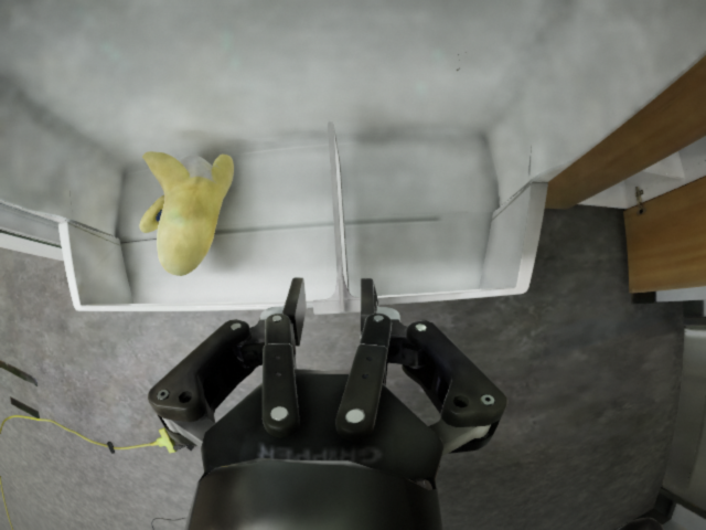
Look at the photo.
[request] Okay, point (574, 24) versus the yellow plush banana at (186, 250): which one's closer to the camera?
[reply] point (574, 24)
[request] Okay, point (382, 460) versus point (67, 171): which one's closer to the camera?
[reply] point (382, 460)
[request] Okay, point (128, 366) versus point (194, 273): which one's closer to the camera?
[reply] point (194, 273)
